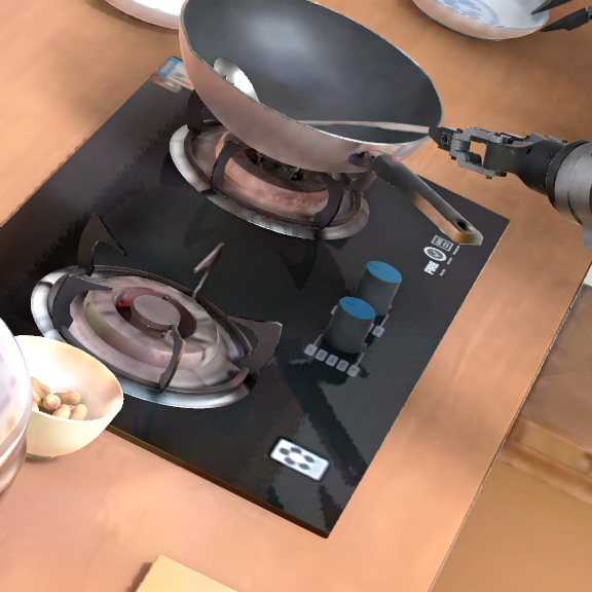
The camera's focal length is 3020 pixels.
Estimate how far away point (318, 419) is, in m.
2.70
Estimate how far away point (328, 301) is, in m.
2.89
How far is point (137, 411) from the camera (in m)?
2.60
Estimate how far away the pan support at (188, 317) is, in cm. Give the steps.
Physical size ≈ 20.8 cm
Edges: (53, 284), (278, 339)
Size in the image = sqrt((278 - 53)^2 + (339 - 284)^2) = 232 px
Depth = focal length * physical size / size in the image = 3020 * 20.8 / 232 = 270.8 cm
